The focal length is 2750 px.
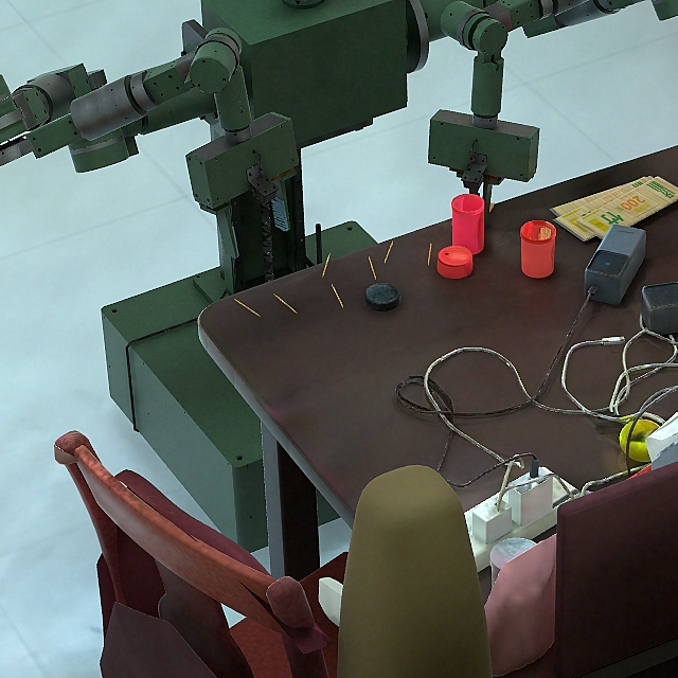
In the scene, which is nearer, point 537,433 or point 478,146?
point 537,433

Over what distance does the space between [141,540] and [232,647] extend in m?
0.17

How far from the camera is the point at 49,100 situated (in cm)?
388.8

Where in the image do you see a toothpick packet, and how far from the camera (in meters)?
(620, 209), 4.054 meters

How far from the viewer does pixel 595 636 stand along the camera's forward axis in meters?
3.27

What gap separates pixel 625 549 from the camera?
3.21 metres

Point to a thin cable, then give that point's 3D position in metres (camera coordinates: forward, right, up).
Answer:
(594, 291), at (3.869, 0.359, 0.066)

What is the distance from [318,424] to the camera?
370.3cm

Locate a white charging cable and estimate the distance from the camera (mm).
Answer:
(609, 341), 3818 mm

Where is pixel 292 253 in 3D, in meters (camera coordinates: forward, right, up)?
(4.737, -0.079, 0.147)

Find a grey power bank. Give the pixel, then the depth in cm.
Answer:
[611,256], 389.9 cm

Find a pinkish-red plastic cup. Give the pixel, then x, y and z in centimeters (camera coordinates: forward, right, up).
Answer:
(463, 228), at (397.3, 18.0, 16.0)

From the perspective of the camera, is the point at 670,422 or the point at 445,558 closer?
the point at 445,558

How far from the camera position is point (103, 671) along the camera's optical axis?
367.4 centimetres

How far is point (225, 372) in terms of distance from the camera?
151.09 inches

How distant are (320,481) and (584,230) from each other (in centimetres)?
65.5

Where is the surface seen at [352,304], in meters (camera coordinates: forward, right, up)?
(3.916, 0.019, 0.049)

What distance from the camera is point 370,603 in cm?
311.9

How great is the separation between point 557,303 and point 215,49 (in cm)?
64.7

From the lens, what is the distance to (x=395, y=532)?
10.019 feet

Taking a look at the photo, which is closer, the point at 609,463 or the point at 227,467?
the point at 609,463

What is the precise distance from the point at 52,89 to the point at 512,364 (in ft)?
2.51
